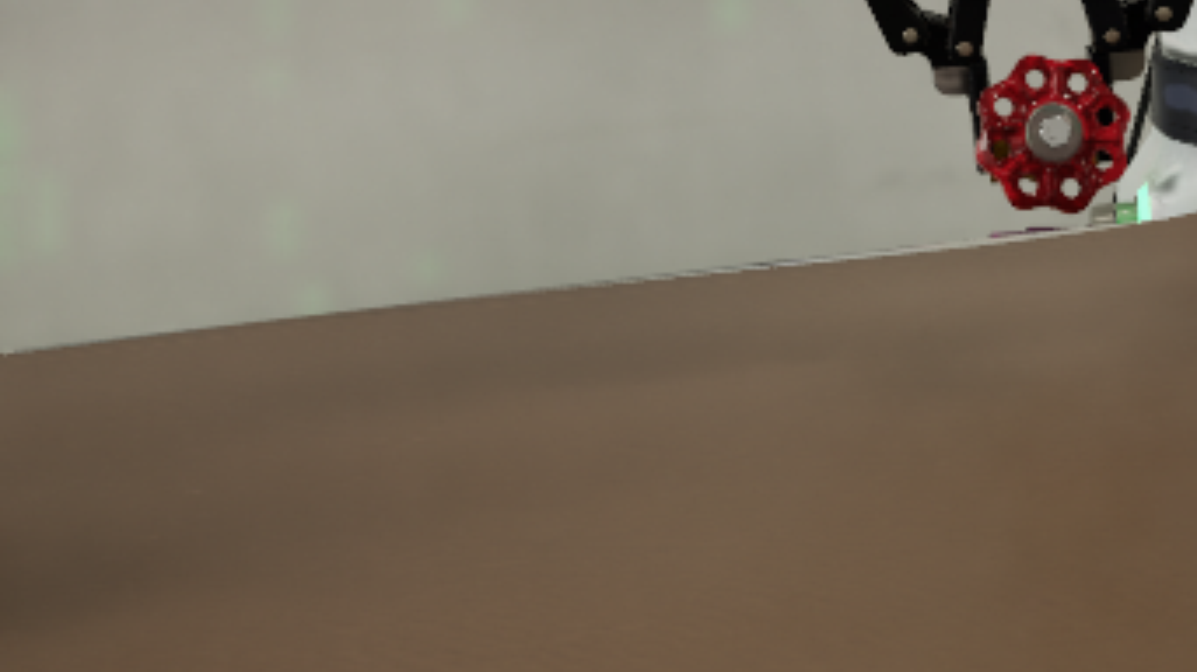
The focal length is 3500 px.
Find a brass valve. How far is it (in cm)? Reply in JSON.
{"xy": [1055, 148], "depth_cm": 115.7}
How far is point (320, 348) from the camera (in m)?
1.335
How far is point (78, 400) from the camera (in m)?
1.288
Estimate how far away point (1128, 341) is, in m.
1.240
